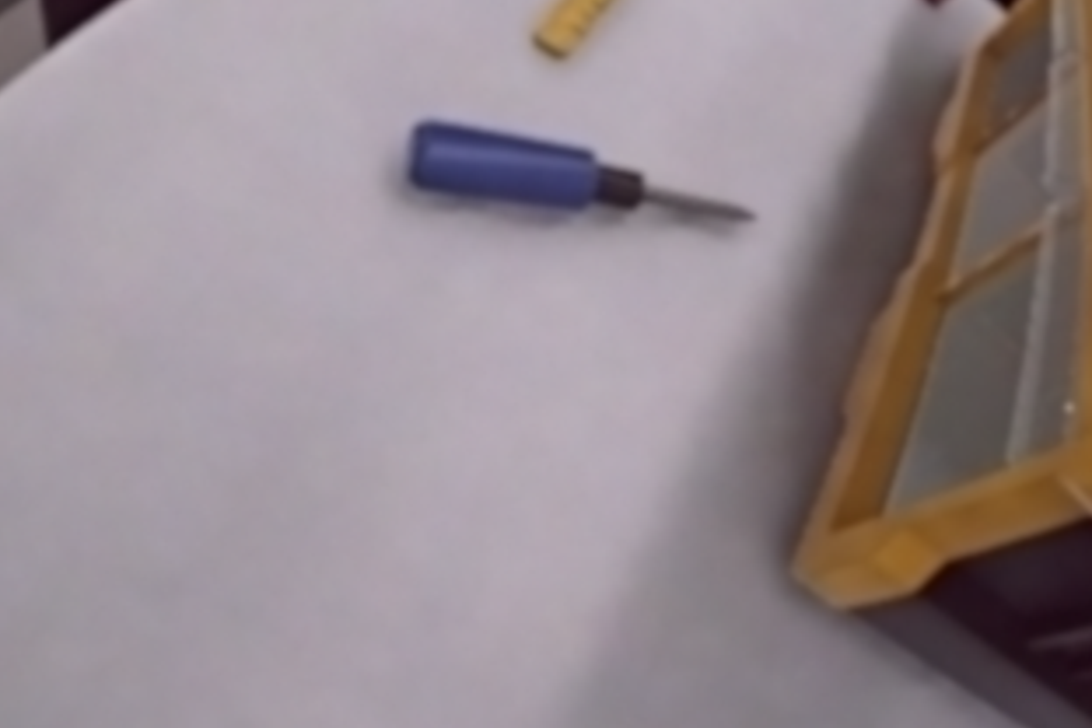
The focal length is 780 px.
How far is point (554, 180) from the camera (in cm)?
24.5
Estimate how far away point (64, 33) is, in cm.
33.3
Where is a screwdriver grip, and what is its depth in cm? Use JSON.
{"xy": [446, 159], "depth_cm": 22.9}
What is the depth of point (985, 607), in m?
0.20
